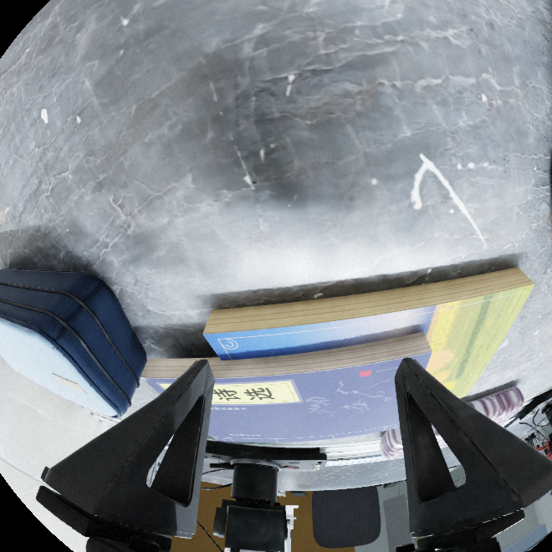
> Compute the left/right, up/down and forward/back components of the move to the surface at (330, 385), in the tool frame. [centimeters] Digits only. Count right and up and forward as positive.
(1.5, -3.5, 2.0)
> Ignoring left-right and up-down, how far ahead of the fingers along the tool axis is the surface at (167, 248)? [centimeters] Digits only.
4.2
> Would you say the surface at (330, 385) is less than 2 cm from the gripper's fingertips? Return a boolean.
False
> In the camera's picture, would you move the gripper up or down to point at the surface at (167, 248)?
up
